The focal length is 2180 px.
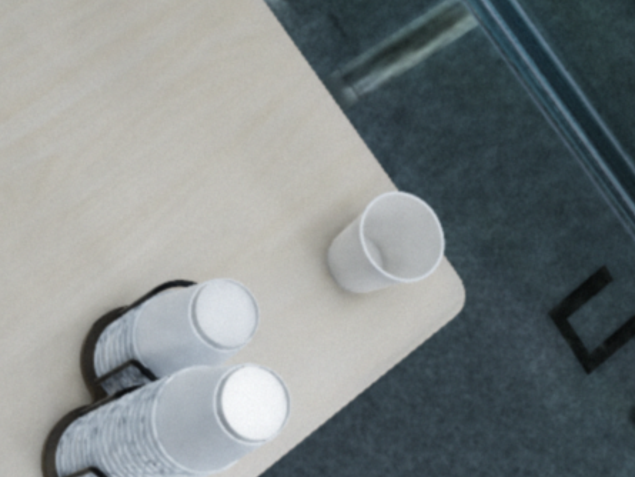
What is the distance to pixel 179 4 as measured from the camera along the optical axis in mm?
2147

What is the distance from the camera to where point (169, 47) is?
2.131 meters

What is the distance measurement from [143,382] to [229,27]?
1.352 ft

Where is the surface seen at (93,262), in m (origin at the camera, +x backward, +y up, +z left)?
(-2.041, -0.022, 0.209)

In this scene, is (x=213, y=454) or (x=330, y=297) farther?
(x=330, y=297)

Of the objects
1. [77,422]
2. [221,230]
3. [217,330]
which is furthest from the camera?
[221,230]

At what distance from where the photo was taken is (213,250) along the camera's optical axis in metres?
2.096

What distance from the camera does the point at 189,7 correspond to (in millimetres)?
2151

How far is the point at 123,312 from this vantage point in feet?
6.583

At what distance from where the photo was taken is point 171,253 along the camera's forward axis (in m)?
2.077

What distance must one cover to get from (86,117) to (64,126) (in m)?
0.024

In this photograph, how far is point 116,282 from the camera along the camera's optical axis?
204.6cm

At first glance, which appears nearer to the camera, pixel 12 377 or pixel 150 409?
pixel 150 409

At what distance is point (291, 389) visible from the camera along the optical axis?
2094 mm

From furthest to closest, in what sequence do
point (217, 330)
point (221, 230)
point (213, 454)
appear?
point (221, 230) → point (217, 330) → point (213, 454)

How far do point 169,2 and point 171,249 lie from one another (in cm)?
25.1

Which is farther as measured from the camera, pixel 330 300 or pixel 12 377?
pixel 330 300

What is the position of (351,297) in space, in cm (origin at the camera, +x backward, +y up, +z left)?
(-214.6, -5.8, -3.4)

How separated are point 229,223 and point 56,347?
0.219 m

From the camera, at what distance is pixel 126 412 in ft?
5.953

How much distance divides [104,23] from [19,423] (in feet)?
1.323

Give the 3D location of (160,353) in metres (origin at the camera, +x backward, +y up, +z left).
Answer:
(-1.883, -0.099, 0.135)

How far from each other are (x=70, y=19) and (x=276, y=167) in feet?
0.809
